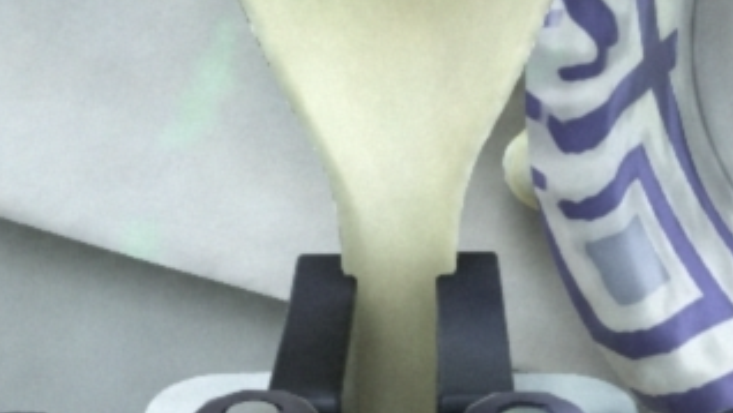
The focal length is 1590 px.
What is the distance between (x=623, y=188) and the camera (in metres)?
0.217

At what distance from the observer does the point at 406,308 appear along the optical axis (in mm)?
176

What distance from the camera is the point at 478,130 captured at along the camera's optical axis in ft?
0.558

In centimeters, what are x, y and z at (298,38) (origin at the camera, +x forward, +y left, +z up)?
(17.0, 0.7, 1.8)

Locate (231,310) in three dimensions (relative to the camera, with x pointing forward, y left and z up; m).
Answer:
(0.262, 0.022, -0.017)

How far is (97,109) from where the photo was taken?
248 millimetres

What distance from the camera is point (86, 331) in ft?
0.866

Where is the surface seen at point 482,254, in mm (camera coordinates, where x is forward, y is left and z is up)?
(179, -13, -5)

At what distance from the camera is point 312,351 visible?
157mm

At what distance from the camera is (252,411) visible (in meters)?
0.140

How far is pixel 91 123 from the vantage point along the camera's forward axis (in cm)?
24.8

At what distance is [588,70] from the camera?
20.8cm
